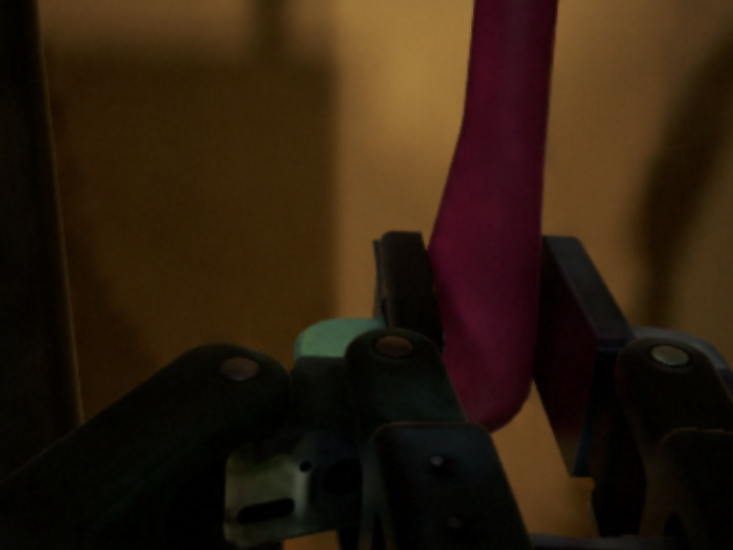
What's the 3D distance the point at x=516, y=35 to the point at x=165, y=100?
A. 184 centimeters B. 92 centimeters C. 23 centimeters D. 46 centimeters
C

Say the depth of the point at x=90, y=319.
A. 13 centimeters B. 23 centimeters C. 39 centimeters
C

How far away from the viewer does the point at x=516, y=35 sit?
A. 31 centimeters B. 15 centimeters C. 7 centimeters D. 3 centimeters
B

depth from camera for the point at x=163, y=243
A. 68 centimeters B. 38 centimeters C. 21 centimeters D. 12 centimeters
B

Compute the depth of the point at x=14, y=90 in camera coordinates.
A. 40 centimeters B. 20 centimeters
B

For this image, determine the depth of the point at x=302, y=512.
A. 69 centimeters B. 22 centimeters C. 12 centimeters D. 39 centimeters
C

